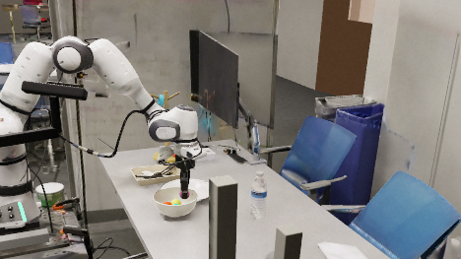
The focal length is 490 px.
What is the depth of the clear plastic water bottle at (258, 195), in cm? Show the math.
Actual span ≈ 17.7 cm
Opposite edges: (258, 176), (258, 220)
Apparent span = 220 - 176 = 44 px
Distance from the camera = focal length · actual span / apparent span = 490 · 17.7 / 44 = 197.1 cm
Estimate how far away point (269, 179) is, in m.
2.289
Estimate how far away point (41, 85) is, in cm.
130.4
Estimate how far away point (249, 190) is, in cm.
216.9
